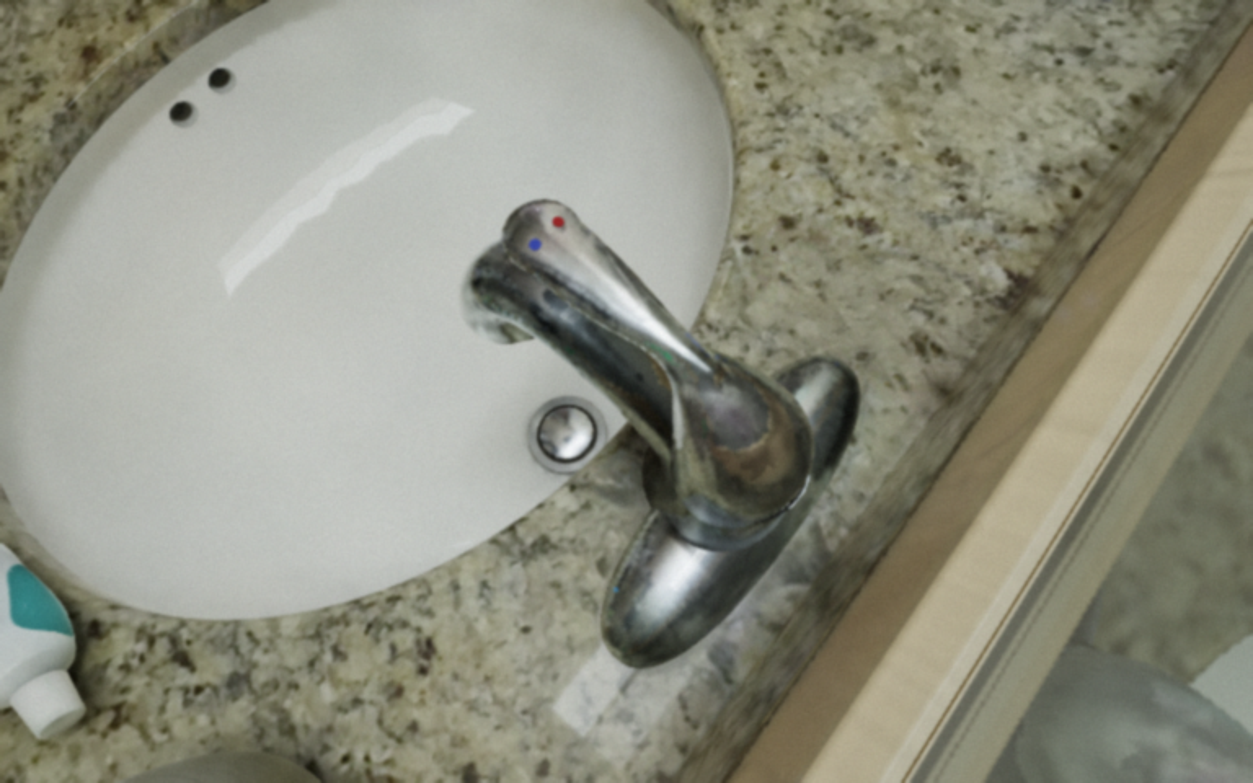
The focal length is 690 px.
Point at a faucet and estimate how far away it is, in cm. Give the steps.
Location: (756, 444)
Edge pixels: (566, 205), (781, 510)
Span in the image = √((781 − 566)² + (510 − 205)²) = 373 px
Real span ≈ 11.4 cm
Depth = focal length × real span / span in the image = 690 × 11.4 / 373 = 21.1 cm
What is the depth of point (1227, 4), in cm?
38.3
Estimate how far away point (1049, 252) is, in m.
0.33
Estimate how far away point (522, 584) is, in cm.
28.8
